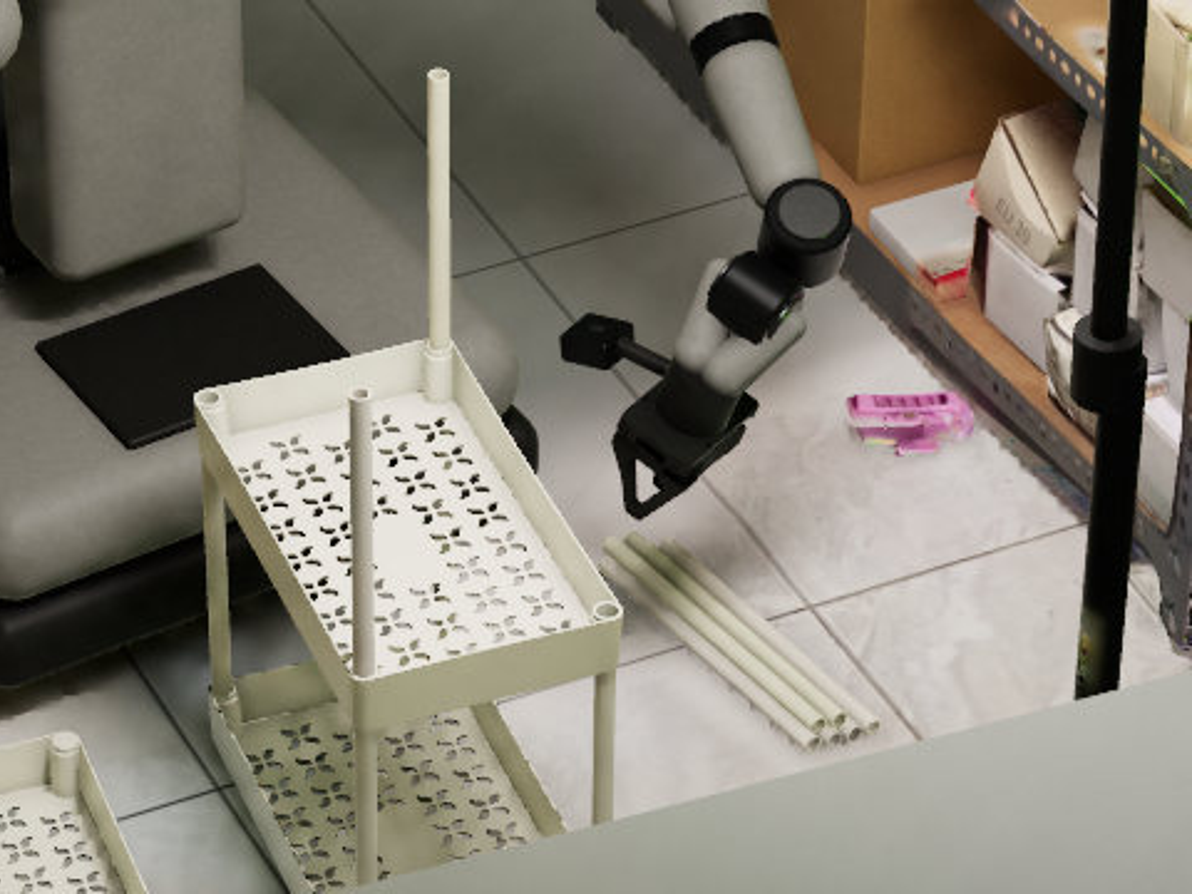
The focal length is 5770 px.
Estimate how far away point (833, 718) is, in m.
4.300
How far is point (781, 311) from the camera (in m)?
4.155
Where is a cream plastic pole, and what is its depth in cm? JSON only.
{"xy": [654, 559], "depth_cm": 444.9}
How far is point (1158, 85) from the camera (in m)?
4.236
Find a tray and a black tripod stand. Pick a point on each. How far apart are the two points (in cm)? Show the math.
Tray: at (55, 768), depth ≈ 425.4 cm
Black tripod stand: at (1108, 368), depth ≈ 326.9 cm
Difference in the image plane ≈ 71.3 cm
Depth difference = 425.4 − 326.9 = 98.5 cm
Distance = √(difference in the image plane² + depth difference²) = √(71.3² + 98.5²) = 121.6 cm
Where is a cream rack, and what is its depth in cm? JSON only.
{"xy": [448, 398], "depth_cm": 419.0}
